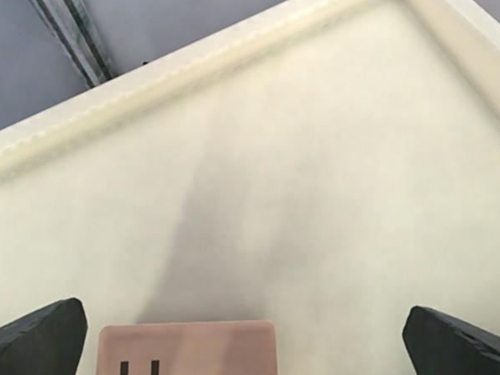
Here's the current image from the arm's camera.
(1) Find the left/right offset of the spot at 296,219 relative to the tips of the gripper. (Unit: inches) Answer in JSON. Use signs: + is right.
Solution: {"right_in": 0.8}
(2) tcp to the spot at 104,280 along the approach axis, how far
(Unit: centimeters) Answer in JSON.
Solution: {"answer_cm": 5.0}
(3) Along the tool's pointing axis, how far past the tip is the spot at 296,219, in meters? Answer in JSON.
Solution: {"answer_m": 0.069}
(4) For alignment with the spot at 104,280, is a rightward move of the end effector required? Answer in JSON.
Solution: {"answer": false}
